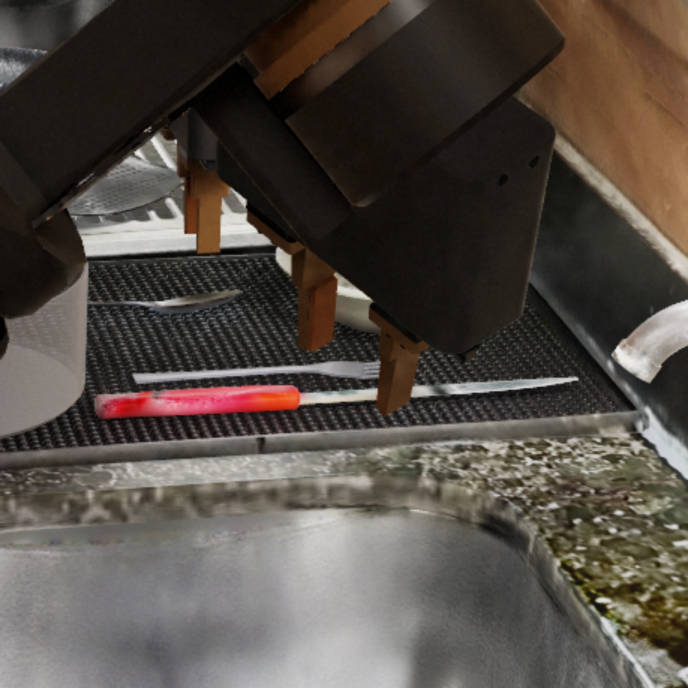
Q: What's the camera depth reading for the point at <305, 636>?
A: About 1.74m.
Q: Is the point at <198, 212> nearer the camera than the point at <123, 63>, or is it the reverse?
A: The point at <123, 63>.
Q: Measure the straight-line distance from the point at <143, 388> to the point at <243, 137>.
A: About 1.07m.
Q: Quick one: the point at <170, 357> or the point at <397, 117>, which is farther out from the camera?
A: The point at <170, 357>.
Q: How far is the point at <243, 137> from me, looking through this camera?
A: About 0.73m.
Q: Quick one: depth of the point at <143, 388>?
A: About 1.79m.
